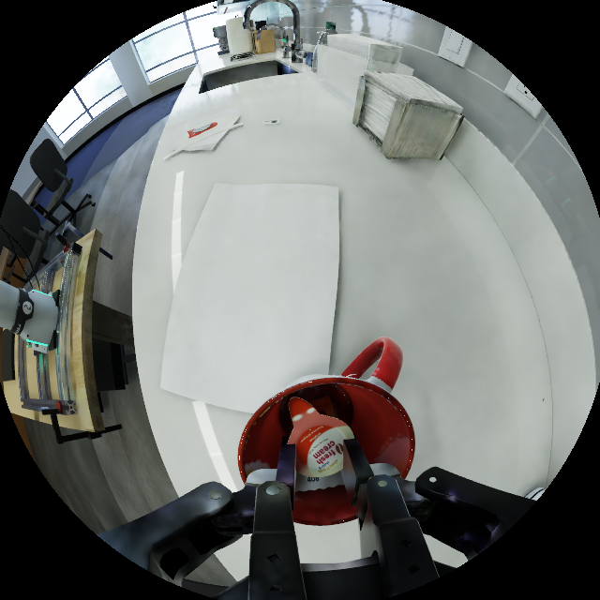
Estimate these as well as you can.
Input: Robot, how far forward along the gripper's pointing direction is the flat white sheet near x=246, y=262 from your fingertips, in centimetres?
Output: 12.9 cm.
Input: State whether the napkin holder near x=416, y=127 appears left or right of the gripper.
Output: Right.
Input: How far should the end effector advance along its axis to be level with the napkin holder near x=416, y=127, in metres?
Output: 0.108 m.
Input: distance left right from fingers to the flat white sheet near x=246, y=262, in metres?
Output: Left: 0.070 m.
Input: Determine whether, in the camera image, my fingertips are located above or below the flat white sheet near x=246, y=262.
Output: Below.
